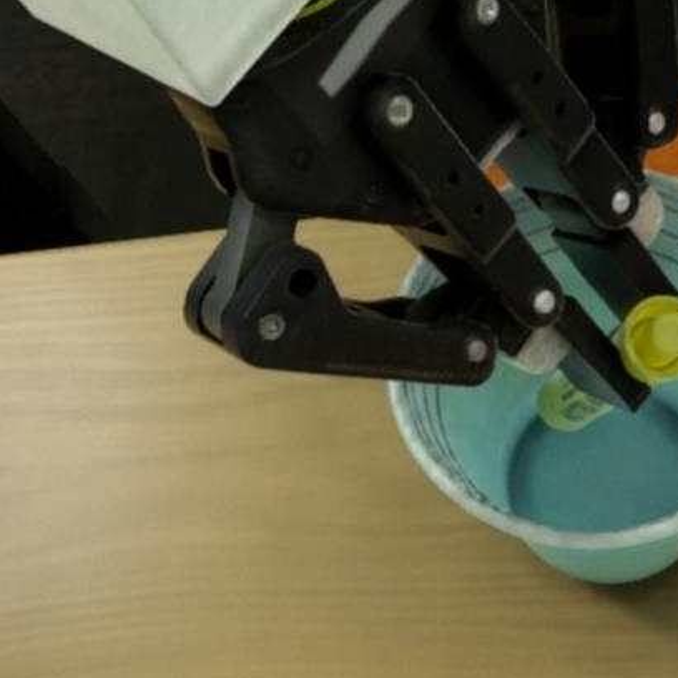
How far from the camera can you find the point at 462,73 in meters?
0.235

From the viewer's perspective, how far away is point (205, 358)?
17.38 inches

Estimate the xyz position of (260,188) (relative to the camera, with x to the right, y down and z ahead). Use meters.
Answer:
(-0.014, -0.027, 0.220)

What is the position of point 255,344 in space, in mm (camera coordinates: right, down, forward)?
(-15, 1, 223)

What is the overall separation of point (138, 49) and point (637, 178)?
0.169 meters

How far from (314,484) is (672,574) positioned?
0.118 metres

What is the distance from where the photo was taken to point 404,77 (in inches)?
8.71

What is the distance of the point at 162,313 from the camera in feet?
1.484

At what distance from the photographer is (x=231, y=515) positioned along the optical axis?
417 millimetres

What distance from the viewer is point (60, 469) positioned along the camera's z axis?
1.438ft

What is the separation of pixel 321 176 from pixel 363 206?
0.44 inches

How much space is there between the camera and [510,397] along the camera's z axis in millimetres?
380

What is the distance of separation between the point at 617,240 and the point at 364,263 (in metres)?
0.183

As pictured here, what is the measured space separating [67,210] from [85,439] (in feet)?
1.949

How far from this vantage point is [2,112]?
918 mm

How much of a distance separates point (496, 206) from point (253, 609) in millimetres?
208

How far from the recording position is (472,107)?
0.780 feet

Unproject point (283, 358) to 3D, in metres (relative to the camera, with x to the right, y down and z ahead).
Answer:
(-0.010, 0.003, 0.227)
